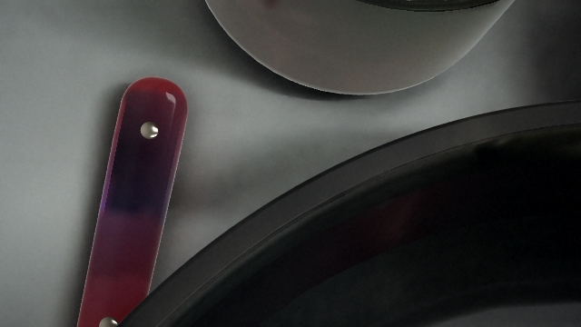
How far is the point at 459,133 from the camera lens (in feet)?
0.629

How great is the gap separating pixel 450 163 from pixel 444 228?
0.097 ft

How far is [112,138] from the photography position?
9.51 inches

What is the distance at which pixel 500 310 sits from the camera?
0.238 meters

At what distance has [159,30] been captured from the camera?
25.3cm

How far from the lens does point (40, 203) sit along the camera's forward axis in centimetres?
23.4

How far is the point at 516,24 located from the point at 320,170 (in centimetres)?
7.7

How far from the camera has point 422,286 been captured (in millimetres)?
231

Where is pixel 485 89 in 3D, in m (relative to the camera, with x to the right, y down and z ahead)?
(0.056, -0.021, 0.264)

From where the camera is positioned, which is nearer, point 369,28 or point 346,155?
point 369,28

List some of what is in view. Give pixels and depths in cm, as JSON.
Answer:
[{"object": "red handled utensil", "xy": [141, 211], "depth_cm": 22.4}]

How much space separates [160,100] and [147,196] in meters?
0.025

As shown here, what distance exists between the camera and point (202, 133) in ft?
0.807

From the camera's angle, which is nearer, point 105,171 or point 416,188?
point 416,188

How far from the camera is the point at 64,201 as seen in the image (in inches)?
9.24

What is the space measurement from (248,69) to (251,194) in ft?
0.118

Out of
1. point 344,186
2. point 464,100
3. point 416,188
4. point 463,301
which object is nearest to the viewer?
point 344,186

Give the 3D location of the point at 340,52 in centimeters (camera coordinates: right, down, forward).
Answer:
(1.2, -2.6, 21.8)
